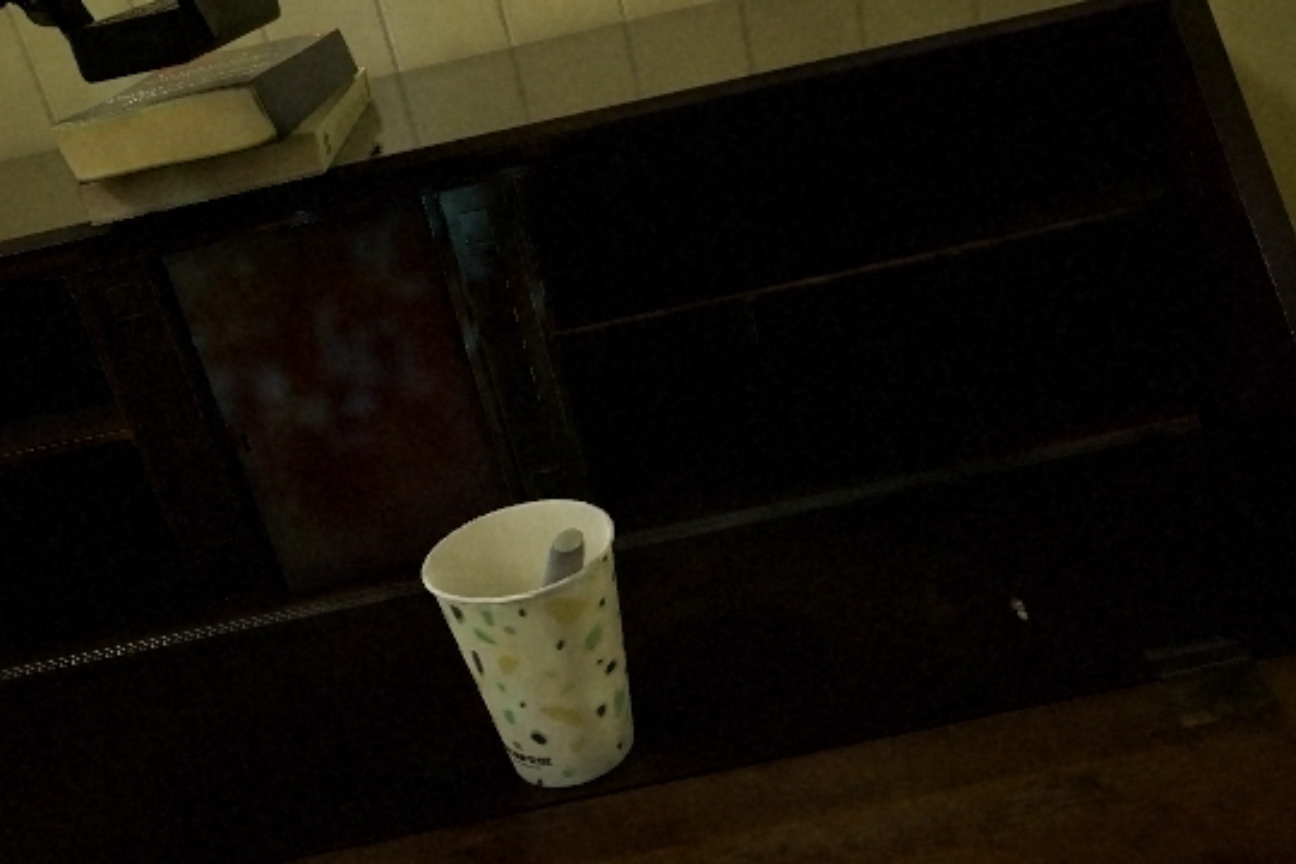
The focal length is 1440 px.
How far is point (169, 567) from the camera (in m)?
0.95
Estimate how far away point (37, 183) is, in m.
0.91
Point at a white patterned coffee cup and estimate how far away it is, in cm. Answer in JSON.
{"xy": [558, 730], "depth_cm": 64.8}
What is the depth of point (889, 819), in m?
0.61
